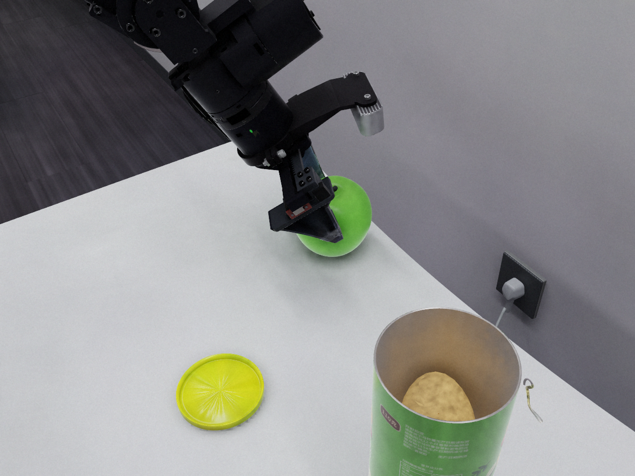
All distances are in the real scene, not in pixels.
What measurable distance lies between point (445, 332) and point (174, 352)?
30.9cm

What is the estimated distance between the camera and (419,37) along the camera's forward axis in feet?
3.419

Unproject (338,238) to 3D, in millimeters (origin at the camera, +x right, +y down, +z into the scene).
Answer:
(19, 1, 601)

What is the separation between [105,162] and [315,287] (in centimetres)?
156.2

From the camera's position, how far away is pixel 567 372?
1029mm

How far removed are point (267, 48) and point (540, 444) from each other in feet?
1.204

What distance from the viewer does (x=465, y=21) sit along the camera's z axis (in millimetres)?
938

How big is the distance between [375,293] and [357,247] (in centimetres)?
7.0

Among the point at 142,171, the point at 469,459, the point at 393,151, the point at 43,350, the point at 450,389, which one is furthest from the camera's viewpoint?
the point at 142,171

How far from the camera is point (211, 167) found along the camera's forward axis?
2.579ft

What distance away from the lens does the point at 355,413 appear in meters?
0.512

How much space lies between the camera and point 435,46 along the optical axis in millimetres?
1016

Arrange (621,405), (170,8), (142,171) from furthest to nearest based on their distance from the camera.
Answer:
(142,171) > (621,405) > (170,8)

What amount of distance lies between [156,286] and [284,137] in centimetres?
20.5

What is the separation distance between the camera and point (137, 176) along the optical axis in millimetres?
776

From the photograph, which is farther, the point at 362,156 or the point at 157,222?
the point at 362,156

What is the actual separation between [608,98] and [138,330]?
60.8cm

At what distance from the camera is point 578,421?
50.1 centimetres

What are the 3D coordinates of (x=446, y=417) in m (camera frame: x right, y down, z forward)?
(0.065, 0.090, 0.320)

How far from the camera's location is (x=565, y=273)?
0.952 meters

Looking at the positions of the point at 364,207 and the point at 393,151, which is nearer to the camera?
the point at 364,207

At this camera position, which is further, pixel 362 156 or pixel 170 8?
pixel 362 156

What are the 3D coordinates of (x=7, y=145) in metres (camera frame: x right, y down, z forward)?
(-1.019, -0.304, 2.101)
